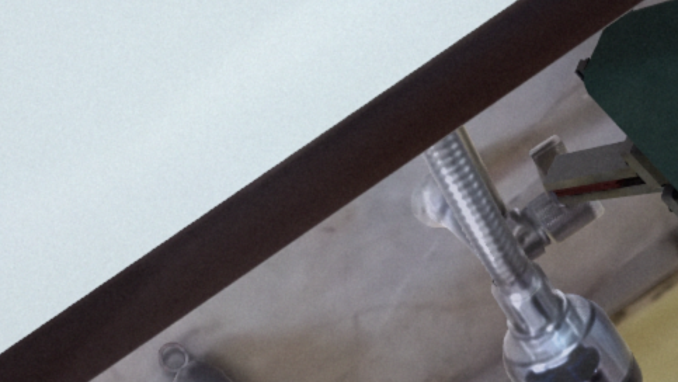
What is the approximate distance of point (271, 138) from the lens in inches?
19.40

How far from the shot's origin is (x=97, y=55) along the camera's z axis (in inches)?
17.58

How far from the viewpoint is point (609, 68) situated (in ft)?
2.58

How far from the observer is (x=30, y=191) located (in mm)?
461

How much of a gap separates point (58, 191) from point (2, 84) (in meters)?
0.04

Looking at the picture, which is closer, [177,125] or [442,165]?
[177,125]

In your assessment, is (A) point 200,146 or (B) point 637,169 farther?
(B) point 637,169

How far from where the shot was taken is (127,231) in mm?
486

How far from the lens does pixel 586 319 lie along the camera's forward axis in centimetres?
80.0

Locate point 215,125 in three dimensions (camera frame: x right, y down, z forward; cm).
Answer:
(-3.1, -1.6, 48.0)

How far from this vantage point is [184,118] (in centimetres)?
47.3

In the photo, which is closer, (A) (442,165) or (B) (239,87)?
(B) (239,87)

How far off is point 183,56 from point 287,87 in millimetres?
35

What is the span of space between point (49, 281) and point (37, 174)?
36mm

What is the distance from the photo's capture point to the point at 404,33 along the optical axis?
49.4 centimetres

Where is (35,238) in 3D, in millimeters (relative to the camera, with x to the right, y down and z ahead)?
(-75, 12, 472)

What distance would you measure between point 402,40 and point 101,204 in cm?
8.9
